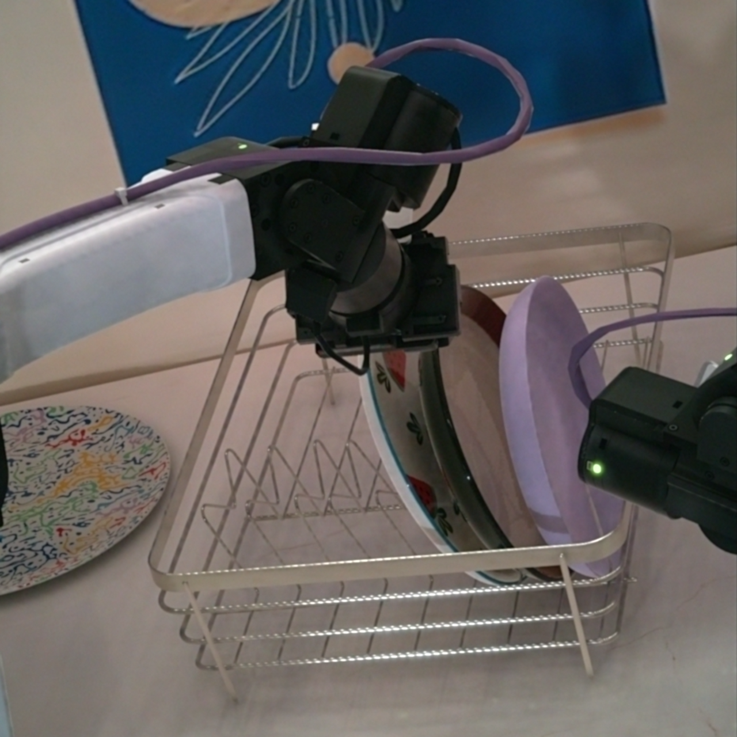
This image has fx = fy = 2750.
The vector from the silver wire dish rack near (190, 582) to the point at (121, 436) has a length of 0.40 m.
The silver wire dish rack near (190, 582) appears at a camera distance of 1.72 m.
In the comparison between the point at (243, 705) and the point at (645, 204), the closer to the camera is the point at (243, 705).
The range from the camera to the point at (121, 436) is 2.10 m.
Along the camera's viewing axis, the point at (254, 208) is 1.43 m out.
